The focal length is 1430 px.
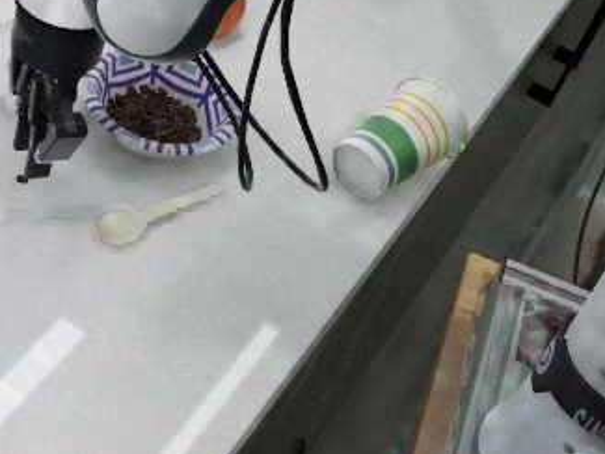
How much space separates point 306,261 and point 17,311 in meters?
0.275

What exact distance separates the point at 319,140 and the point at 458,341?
0.771ft

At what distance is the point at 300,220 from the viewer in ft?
4.307

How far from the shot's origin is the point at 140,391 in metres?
1.117

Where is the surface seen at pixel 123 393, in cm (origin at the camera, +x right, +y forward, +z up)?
(-14.0, 111.0, -13.1)

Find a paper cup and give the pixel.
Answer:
(399, 125)

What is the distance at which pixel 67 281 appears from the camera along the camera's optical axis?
117.3 centimetres

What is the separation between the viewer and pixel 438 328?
2532mm

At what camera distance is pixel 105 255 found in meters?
1.207

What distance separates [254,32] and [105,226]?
1.175ft

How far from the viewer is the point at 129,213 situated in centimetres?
124.2

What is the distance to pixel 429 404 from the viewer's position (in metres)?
1.329

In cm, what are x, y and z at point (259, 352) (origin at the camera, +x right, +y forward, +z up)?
(-3.6, 118.4, -10.4)

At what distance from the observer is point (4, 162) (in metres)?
1.248
